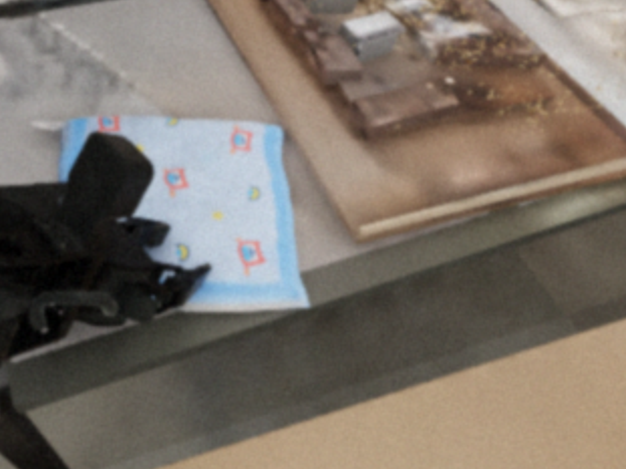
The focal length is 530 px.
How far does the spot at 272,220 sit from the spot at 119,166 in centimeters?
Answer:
27.0 cm
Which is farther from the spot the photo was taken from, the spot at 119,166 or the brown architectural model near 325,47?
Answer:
the brown architectural model near 325,47
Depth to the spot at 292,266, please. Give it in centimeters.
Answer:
56.0 cm
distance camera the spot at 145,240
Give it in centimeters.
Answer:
52.1 cm
